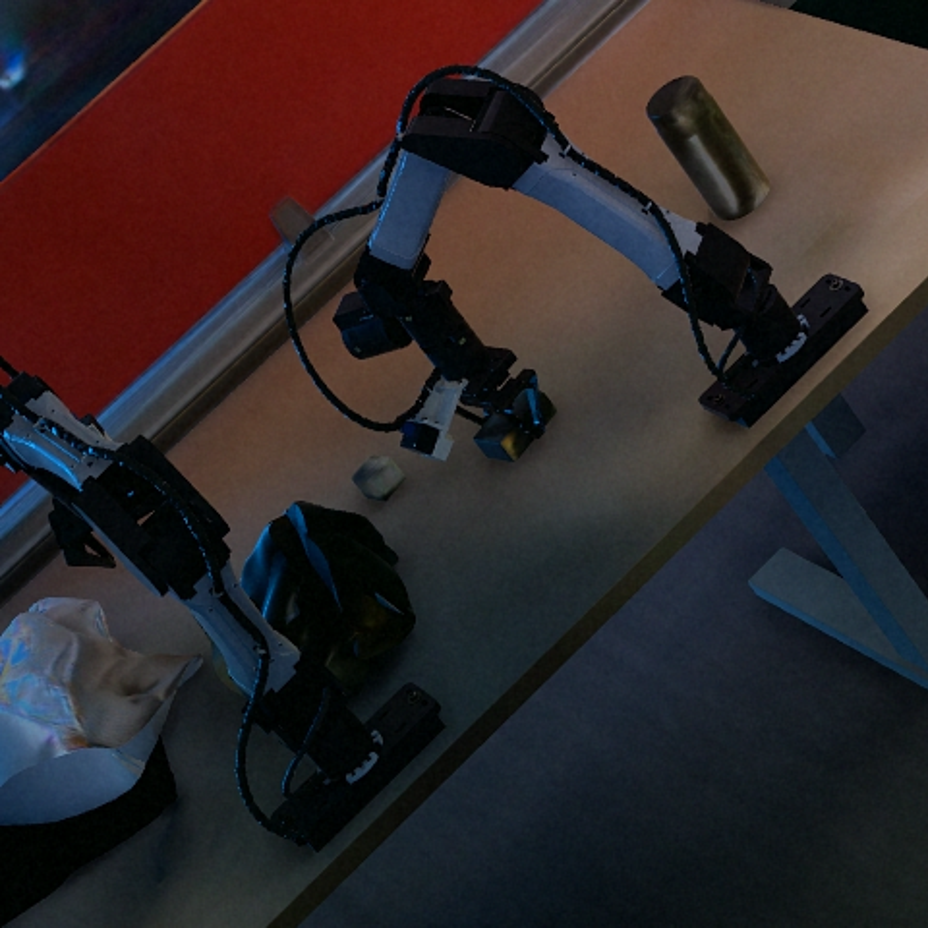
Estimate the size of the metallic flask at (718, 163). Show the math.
True span ≈ 17.4 cm
Edge pixels: (664, 85), (751, 212)
Apparent span = sqrt((751 - 664)^2 + (212 - 85)^2) = 154 px
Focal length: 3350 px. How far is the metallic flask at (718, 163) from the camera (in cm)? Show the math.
Depth = focal length * true span / apparent span = 3350 * 17.4 / 154 = 378.5 cm
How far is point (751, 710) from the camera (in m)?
4.386
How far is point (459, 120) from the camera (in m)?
3.359
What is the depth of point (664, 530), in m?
3.412
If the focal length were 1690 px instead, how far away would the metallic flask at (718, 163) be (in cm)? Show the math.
Depth = focal length * true span / apparent span = 1690 * 17.4 / 154 = 190.9 cm
